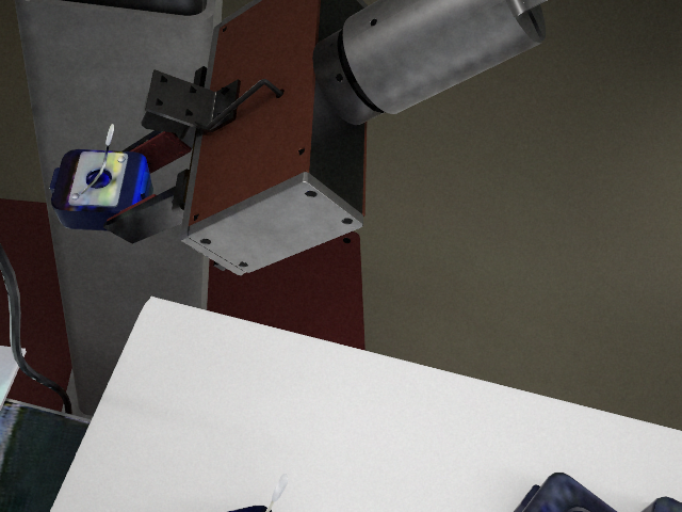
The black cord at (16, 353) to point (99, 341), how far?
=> The distance from the black cord at (16, 353) to point (99, 341) is 47.8 centimetres.
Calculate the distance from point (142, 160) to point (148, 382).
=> A string stretched from point (142, 160) to point (148, 382) would measure 13.5 centimetres.
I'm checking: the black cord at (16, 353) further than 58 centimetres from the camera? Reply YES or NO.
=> NO
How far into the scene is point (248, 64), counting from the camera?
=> In camera coordinates, point (248, 64) has a depth of 43.9 centimetres.
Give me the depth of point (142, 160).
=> In this image, the depth of point (142, 160) is roughly 50.1 centimetres.
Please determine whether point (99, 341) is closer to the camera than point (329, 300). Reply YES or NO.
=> YES
